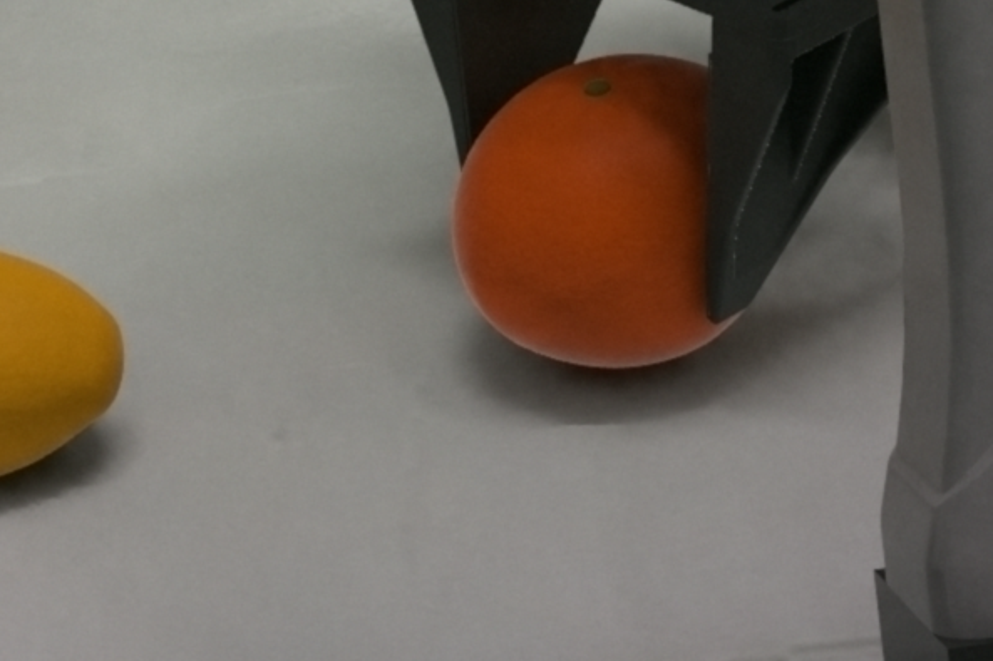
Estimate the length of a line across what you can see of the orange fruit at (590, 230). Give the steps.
Real size ~ 7.0 cm
Opposite edges: (567, 65), (609, 366)
Apparent size = sqrt((609 - 567)**2 + (366 - 65)**2) = 304 px
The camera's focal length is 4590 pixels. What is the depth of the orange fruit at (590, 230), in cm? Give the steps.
Distance = focal length * real size / apparent size = 4590 * 7.0 / 304 = 105.7 cm
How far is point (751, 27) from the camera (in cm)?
98.4
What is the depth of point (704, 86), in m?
1.045
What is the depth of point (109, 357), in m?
1.032
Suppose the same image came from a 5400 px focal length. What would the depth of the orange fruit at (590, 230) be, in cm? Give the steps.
Distance = focal length * real size / apparent size = 5400 * 7.0 / 304 = 124.3 cm
